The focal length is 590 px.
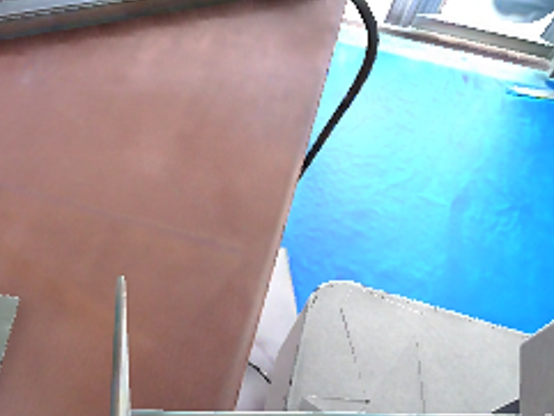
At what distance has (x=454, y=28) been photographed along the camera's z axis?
1.44 meters

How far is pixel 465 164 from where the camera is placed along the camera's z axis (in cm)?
127.4

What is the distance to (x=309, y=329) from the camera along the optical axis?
72.6 cm

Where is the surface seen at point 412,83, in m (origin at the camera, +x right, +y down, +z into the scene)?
(0.274, -0.265, 1.378)

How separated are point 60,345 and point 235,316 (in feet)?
0.21

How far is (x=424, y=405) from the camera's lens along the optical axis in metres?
0.70

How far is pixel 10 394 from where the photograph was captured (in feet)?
0.62

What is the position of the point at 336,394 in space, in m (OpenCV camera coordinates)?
(0.061, 0.211, 0.690)

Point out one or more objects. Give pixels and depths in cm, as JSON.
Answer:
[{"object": "black power cord", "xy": [364, 10], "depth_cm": 32.7}]

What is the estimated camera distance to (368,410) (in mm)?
689

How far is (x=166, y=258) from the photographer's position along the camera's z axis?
0.23 m

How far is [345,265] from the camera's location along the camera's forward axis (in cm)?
109.0
